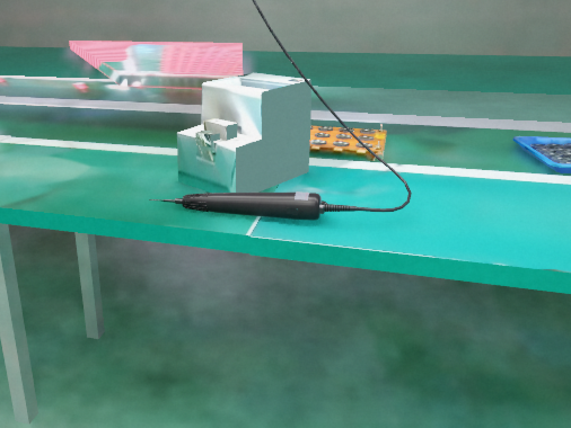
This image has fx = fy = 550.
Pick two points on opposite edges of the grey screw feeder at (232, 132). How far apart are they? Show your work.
Actual span: about 21.1 cm
Opposite edges: (177, 132), (310, 132)
Span in pixels = 310 - 177 = 133 px
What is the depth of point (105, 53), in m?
2.166
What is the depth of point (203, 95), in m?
0.853
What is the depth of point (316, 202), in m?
0.694
